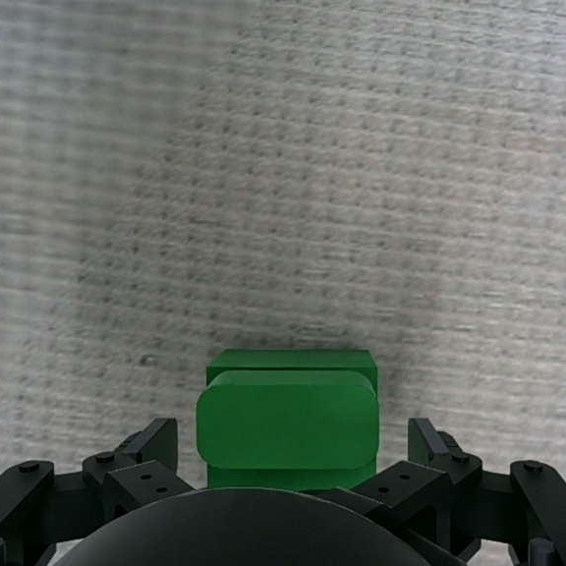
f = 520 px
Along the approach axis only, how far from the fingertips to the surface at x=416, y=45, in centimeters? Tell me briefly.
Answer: Estimated 2.5 centimeters.
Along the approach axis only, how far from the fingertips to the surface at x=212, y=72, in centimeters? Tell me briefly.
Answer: Estimated 2.5 centimeters.
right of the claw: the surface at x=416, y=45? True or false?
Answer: true
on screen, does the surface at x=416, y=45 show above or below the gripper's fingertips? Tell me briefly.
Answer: The surface at x=416, y=45 appears above the gripper's fingertips in the picture.
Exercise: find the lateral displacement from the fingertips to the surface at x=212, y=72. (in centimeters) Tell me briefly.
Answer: That's 3.5 centimeters left.
